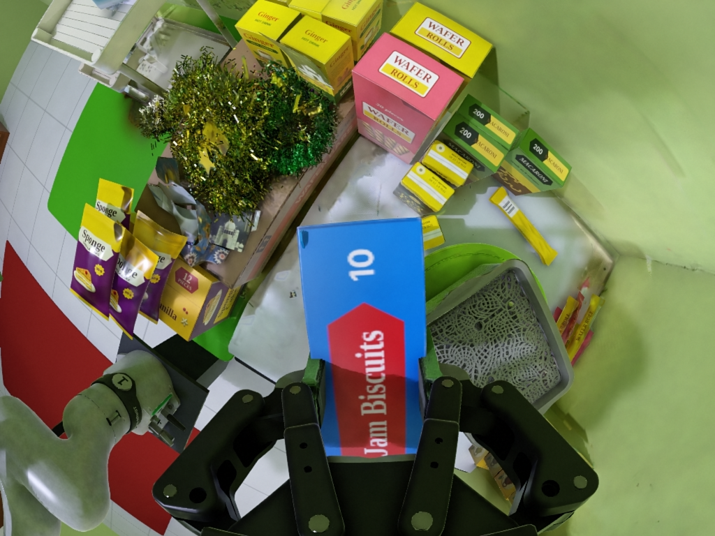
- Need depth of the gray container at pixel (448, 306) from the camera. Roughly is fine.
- 36 centimetres
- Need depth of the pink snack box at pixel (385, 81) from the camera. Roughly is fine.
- 28 centimetres
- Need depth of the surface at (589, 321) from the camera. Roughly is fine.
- 49 centimetres
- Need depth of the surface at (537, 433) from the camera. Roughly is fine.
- 8 centimetres
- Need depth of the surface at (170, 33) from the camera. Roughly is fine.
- 49 centimetres
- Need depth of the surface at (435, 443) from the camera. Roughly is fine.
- 8 centimetres
